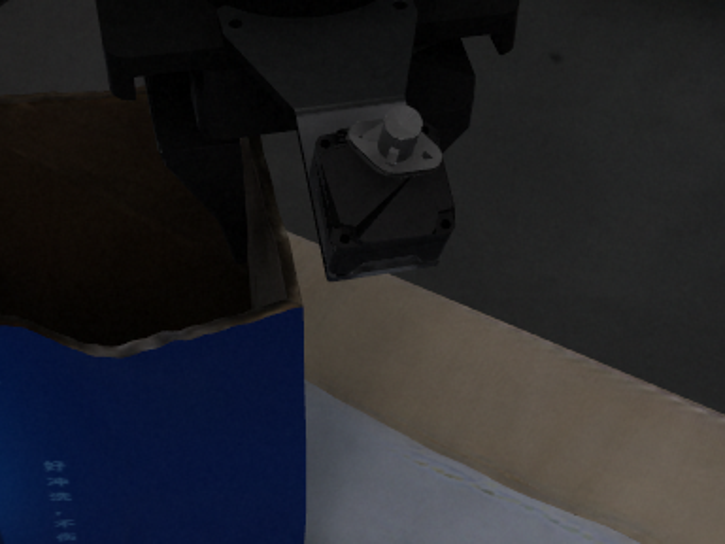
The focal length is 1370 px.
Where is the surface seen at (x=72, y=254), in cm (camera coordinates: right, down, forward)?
(-9.8, -0.6, 46.7)

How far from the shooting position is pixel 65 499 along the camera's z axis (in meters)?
0.406

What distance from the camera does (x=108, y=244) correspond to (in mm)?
467

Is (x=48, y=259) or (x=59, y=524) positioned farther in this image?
(x=48, y=259)

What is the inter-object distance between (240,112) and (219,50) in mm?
19

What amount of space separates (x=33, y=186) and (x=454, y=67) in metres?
0.162

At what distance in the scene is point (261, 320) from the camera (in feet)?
1.195

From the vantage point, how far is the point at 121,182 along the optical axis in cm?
44.7

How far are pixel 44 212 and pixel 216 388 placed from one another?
10.6 cm

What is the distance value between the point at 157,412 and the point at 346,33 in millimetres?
127

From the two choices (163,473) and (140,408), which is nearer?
(140,408)

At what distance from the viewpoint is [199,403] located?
0.387m

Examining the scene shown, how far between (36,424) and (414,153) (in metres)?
0.158

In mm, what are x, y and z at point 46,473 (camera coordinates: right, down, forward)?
(-91, 58, 395)

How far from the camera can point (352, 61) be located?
315mm

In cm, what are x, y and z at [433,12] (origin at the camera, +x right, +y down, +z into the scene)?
(1.7, -6.3, 33.4)

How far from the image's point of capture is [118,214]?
45.7 centimetres

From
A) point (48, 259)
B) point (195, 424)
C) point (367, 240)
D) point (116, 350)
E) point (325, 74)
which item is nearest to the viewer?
point (367, 240)

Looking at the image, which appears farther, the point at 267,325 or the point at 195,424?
the point at 195,424

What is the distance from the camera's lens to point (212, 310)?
1.641 feet

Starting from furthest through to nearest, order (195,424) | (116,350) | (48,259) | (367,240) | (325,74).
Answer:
(48,259)
(195,424)
(116,350)
(325,74)
(367,240)

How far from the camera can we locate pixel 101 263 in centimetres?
47.3

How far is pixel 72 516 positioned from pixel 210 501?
0.042 meters
